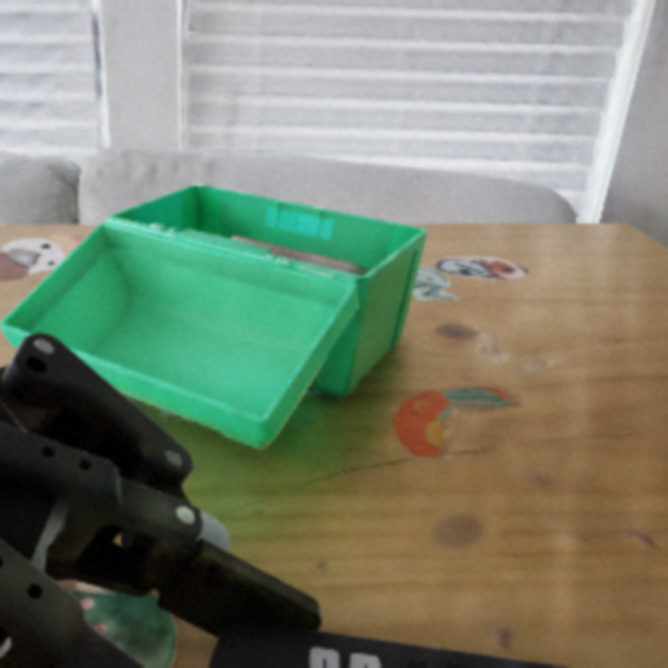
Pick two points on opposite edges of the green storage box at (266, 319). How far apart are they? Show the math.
Actual size ≈ 16.4 cm
Endpoints: (55, 267), (388, 350)
Size in the image = √((388 − 55)² + (350 − 267)²) = 343 px
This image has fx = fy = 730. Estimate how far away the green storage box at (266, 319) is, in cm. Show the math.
Depth = focal length × actual size ÷ size in the image = 730 × 16.4 ÷ 343 = 34.9 cm
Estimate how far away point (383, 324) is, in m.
0.345
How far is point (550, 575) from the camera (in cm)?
23.5
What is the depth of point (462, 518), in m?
0.259
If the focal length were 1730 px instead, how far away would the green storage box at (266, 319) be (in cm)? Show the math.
Depth = focal length × actual size ÷ size in the image = 1730 × 16.4 ÷ 343 = 82.7 cm
